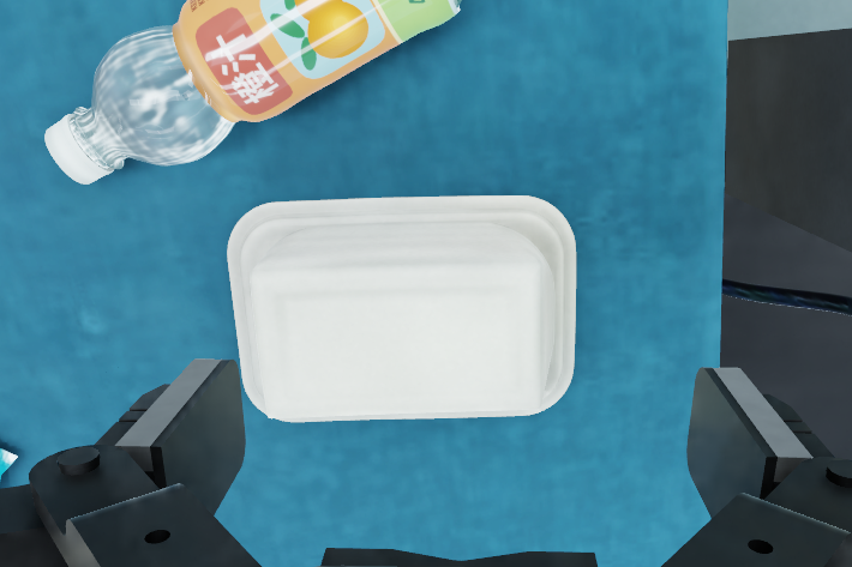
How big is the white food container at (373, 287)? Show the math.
True size ≈ 18.7 cm
Opposite edges: (234, 312), (575, 303)
Size in pixels = √((575 - 234)² + (312 - 303)²) = 341 px
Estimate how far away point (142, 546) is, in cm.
7.9
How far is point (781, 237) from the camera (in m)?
1.042
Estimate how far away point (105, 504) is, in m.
0.095
